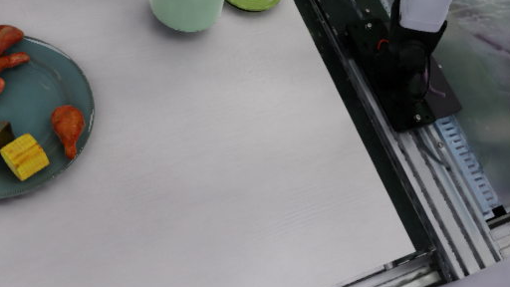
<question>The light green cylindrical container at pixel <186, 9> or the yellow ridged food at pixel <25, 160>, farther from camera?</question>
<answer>the light green cylindrical container</answer>
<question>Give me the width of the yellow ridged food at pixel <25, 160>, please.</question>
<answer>4.3 centimeters</answer>
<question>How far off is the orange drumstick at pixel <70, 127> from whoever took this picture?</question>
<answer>63.8 centimeters</answer>
